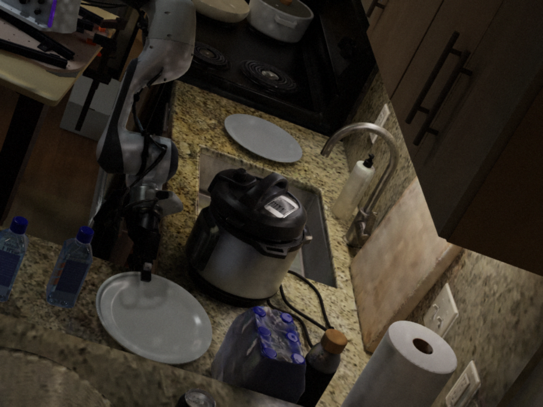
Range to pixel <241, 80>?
3.4 m
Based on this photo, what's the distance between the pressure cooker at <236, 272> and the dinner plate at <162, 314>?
0.2 m
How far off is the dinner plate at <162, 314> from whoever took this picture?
2.2 m
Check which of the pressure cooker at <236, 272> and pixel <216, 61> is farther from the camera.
pixel <216, 61>
